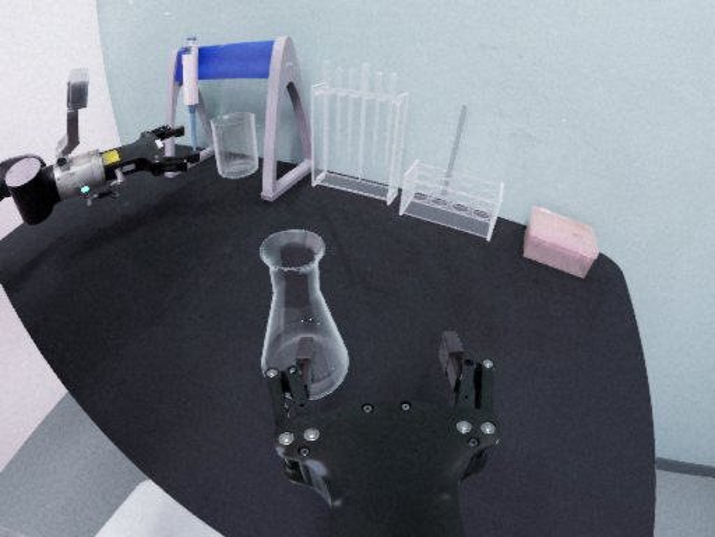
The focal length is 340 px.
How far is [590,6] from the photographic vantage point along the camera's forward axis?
11.55 inches

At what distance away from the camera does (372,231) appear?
1.672ft

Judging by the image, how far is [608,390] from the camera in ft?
0.979

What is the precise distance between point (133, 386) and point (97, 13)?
117.7 cm

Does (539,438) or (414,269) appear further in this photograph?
(414,269)

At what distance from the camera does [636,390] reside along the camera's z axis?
0.294 m

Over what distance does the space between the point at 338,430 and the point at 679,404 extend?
1098mm

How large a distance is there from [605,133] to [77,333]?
81.2cm

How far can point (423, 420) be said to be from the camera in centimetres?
12.3

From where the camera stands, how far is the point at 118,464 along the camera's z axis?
2.525ft

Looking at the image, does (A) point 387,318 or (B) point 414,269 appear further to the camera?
(B) point 414,269

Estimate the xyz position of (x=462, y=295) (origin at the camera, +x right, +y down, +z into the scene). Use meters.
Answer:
(0.135, 0.035, 0.412)

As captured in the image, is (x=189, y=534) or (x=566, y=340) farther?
(x=189, y=534)

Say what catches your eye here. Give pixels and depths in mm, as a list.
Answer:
- clear glass beaker (240, 139): 583 mm
- tall clear rack (355, 186): 596 mm
- low test tube rack (454, 217): 543 mm
- pink pipette tip box (562, 237): 435 mm

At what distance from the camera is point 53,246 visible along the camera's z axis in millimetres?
447

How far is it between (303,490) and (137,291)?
0.332 metres

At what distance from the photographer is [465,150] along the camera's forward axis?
530 mm

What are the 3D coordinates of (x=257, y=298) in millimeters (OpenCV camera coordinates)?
(-121, 36, 392)
